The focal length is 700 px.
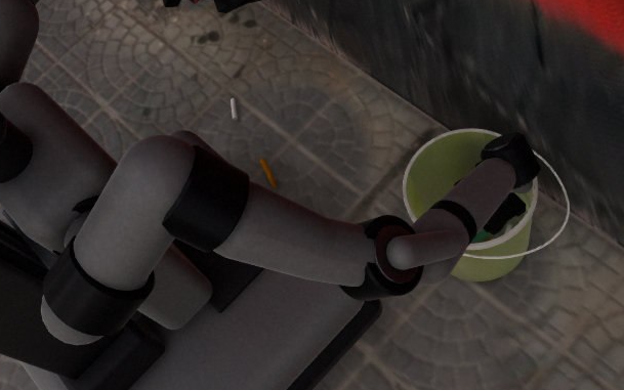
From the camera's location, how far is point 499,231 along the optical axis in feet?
3.89

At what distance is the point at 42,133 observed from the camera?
0.73 metres

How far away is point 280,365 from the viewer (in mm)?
1024

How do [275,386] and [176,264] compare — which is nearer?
[176,264]

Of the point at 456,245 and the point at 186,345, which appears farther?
the point at 186,345

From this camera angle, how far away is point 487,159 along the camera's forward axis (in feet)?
3.06

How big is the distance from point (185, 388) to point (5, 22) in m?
0.56

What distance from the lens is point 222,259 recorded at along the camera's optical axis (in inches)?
43.27

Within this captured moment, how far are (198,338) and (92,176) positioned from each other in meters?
0.43

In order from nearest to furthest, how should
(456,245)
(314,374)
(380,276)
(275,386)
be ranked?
(380,276) → (456,245) → (275,386) → (314,374)

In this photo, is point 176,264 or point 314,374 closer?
point 176,264

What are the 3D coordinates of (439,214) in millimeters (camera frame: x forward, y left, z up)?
(831, -149, -23)

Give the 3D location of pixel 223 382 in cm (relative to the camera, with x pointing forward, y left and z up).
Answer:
(102.4, 12.8, -27.2)

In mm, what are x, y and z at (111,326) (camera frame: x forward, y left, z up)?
(701, 200, -131)

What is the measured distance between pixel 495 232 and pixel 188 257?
0.51 metres

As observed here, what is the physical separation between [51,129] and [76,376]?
16.05 inches

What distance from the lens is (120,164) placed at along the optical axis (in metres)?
0.64

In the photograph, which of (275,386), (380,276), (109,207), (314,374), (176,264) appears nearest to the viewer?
(109,207)

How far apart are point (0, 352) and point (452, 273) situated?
2.320 feet

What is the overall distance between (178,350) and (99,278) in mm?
421

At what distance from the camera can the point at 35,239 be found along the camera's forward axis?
2.328 ft

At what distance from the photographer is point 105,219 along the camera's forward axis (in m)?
0.65

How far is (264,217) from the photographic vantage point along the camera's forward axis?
0.67 meters
